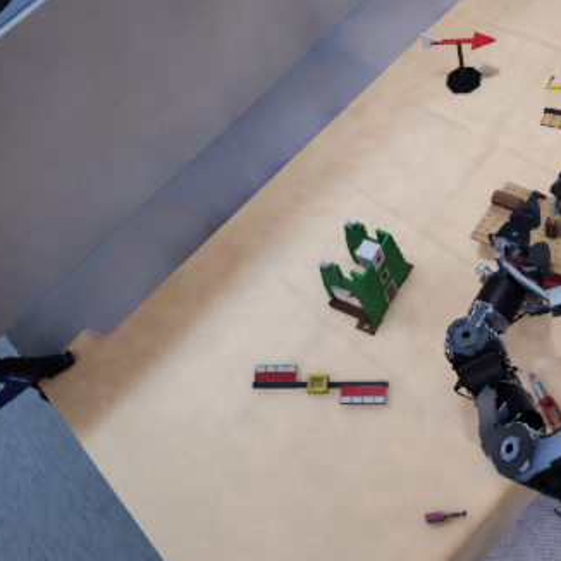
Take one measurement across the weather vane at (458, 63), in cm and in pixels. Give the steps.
Actual size ≈ 11.2 cm
Edges: (458, 37), (460, 94)
Size in the image = √((460 - 458)² + (94 - 37)²) = 57 px
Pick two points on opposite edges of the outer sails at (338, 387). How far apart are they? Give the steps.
Actual size ≈ 21.7 cm
Edges: (254, 373), (385, 396)
Size in the image = √((385 - 254)² + (396 - 373)²) = 133 px
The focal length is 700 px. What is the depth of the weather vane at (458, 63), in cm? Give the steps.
Depth = focal length · actual size / size in the image = 700 · 11.2 / 57 = 137.5 cm
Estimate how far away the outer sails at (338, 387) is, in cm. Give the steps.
Depth = focal length · actual size / size in the image = 700 · 21.7 / 133 = 114.2 cm
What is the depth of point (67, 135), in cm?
121.4
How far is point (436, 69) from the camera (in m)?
1.389
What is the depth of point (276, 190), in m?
1.338
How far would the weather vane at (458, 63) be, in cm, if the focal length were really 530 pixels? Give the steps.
Depth = focal length · actual size / size in the image = 530 · 11.2 / 57 = 104.1 cm
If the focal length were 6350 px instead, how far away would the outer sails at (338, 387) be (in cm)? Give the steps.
Depth = focal length · actual size / size in the image = 6350 · 21.7 / 133 = 1036.1 cm
